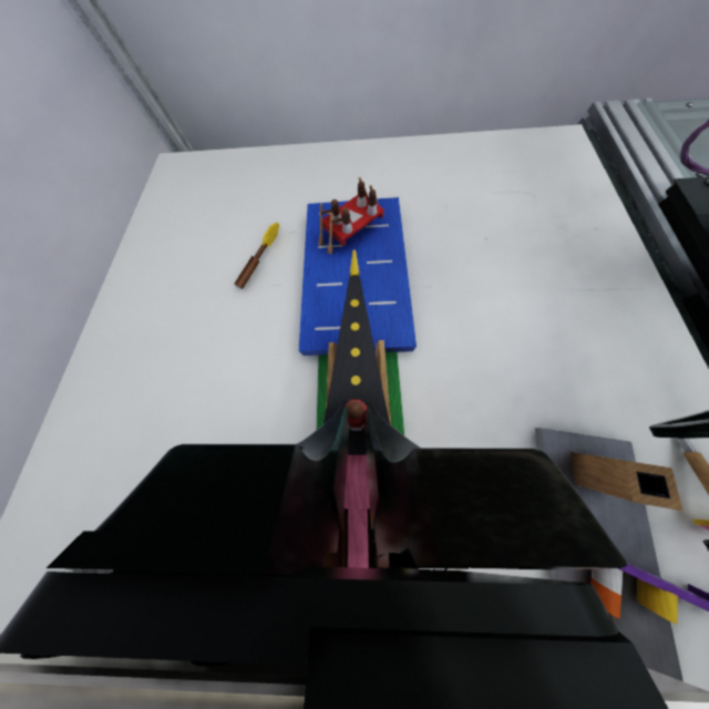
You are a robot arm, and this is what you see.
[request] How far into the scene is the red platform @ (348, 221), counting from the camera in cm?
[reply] 22.3 cm or so.
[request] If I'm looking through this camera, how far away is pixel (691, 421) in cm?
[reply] Somewhere near 8.6 cm.
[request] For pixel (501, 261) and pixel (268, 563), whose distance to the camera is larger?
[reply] It's pixel (501, 261).
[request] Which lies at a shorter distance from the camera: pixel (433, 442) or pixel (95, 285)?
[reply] Looks like pixel (433, 442).
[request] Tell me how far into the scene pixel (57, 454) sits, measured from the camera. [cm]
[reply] Approximately 22.0 cm.
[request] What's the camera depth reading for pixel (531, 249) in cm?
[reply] That's 26.5 cm.
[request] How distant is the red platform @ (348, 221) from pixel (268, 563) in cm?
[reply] approx 26.0 cm
